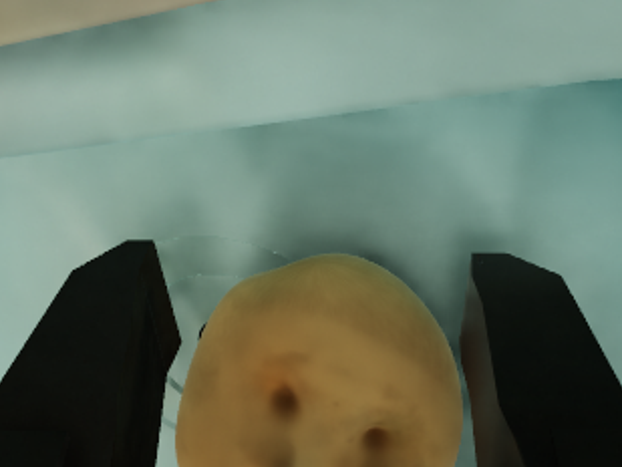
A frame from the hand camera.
Looking at the spot at pixel (141, 182) and the spot at pixel (494, 162), what sits nearer the lens is the spot at pixel (494, 162).
Judging by eye, the spot at pixel (19, 369) is 11.5 cm from the camera.
The range from the camera to the spot at pixel (304, 274) is 14.3 cm.
Measured from the camera, the spot at pixel (349, 168) is 15.7 cm away.
The camera sees the spot at pixel (538, 222) at a depth of 15.3 cm.
